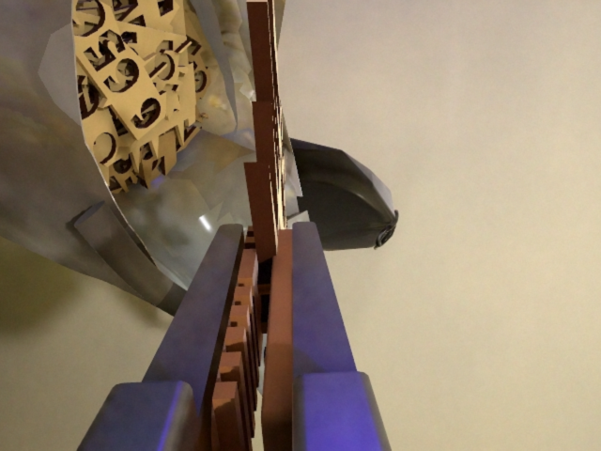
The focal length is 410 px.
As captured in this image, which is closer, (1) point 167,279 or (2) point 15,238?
(1) point 167,279

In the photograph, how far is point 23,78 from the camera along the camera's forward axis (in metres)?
0.105

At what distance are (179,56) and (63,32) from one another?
0.495 ft

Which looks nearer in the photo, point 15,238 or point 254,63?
point 254,63

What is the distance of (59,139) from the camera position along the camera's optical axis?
118 mm

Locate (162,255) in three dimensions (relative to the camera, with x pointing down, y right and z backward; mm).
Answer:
(16, -76, -233)

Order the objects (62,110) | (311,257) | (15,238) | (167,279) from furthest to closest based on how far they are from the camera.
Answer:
(15,238), (167,279), (62,110), (311,257)

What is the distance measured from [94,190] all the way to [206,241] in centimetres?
13.9

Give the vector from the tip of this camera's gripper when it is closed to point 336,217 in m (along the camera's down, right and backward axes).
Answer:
(-0.014, 0.036, -0.277)

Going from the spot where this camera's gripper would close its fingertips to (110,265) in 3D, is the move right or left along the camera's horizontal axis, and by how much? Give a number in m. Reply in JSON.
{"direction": "left", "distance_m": 0.062}

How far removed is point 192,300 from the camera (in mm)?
53

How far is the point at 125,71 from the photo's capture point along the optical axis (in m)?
0.216

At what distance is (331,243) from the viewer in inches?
17.00

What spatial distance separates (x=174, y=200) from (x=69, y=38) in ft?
0.585

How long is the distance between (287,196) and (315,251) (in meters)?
0.213

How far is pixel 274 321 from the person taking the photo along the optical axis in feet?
0.161

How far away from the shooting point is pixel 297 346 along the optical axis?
4.4cm

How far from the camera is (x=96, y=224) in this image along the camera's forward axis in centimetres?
13.6

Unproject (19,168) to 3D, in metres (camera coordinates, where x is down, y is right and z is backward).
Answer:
(-0.018, -0.088, -0.134)

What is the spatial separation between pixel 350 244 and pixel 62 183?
318mm

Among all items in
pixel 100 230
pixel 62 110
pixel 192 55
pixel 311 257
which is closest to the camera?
pixel 311 257

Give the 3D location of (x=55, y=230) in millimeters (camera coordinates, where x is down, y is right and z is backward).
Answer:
(2, -95, -165)

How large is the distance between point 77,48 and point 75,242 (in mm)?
81

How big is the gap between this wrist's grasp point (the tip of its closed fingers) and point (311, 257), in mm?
15

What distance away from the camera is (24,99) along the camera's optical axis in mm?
110

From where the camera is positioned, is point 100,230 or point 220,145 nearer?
point 100,230

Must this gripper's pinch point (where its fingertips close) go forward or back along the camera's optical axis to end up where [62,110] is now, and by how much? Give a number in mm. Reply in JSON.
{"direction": "forward", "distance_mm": 34}
